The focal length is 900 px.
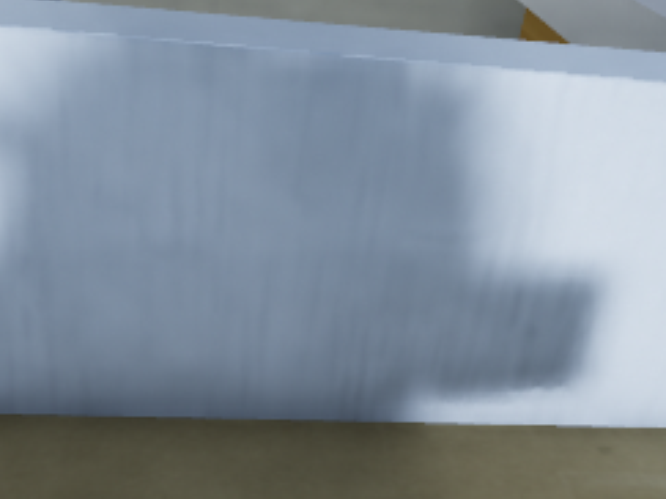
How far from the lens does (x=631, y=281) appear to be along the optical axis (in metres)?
0.192

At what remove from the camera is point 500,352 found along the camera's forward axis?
0.198 metres

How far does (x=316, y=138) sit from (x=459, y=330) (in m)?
0.053

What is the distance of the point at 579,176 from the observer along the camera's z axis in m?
0.181

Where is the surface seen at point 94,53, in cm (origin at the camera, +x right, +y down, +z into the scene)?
(-4.3, -3.5, 16.3)

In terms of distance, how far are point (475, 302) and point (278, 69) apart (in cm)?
6.4

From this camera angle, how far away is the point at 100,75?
0.165 m

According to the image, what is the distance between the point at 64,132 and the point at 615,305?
0.118m

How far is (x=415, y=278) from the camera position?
189 millimetres

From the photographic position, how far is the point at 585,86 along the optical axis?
173 millimetres

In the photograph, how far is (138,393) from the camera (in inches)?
7.75

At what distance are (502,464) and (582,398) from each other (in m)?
0.027

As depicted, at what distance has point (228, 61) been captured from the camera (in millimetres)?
166

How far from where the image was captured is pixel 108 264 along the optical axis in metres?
0.182

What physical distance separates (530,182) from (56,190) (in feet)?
0.303

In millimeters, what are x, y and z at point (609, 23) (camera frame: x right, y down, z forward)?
(150, -122, 524)

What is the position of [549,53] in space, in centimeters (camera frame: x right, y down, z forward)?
(4.2, -3.8, 18.5)
